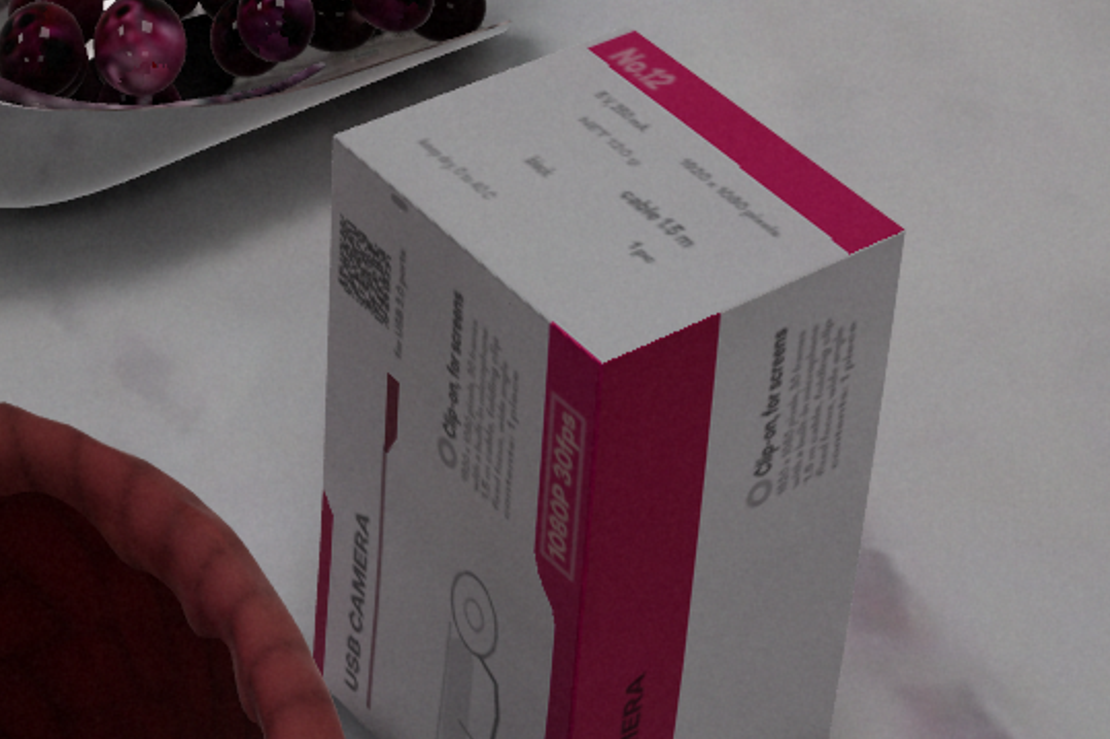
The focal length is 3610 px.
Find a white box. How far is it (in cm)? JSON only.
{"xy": [668, 414], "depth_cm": 59.4}
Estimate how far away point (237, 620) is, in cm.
44.5
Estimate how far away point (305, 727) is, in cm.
43.3
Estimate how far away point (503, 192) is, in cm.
61.2
